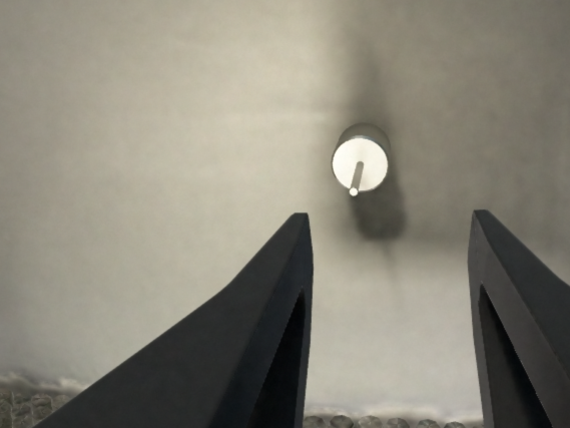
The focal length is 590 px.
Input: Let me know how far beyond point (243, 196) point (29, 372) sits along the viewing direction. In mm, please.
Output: 50
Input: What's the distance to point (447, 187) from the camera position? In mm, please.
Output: 183
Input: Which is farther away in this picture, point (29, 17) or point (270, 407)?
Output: point (29, 17)
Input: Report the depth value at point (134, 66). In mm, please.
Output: 188
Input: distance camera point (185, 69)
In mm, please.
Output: 186
